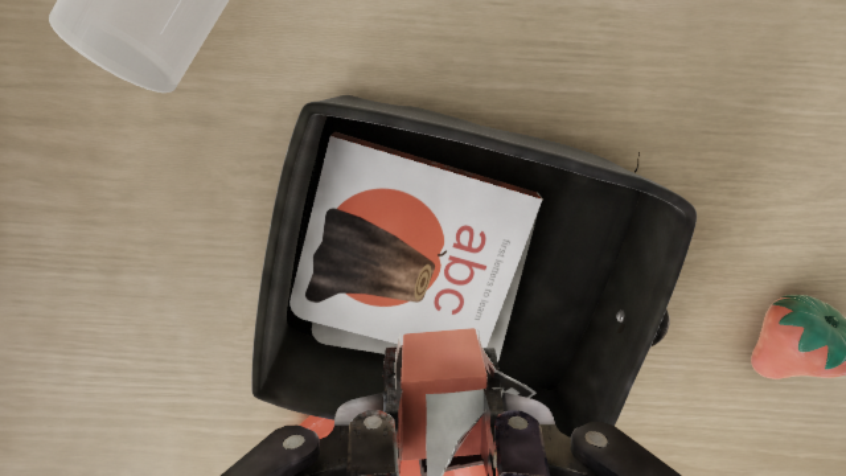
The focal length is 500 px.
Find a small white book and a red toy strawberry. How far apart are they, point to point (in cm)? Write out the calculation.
Small white book: pixel (374, 200), depth ≈ 22.7 cm
Red toy strawberry: pixel (813, 337), depth ≈ 24.8 cm
Gap in the image plane ≈ 22.7 cm
Depth gap = 24.8 - 22.7 = 2.1 cm
Straight-line distance = sqrt(gap in the image plane^2 + depth gap^2) = sqrt(22.7^2 + 2.1^2) = 22.8 cm
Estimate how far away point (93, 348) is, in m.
0.286
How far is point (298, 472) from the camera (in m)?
0.117
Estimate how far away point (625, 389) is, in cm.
22.1
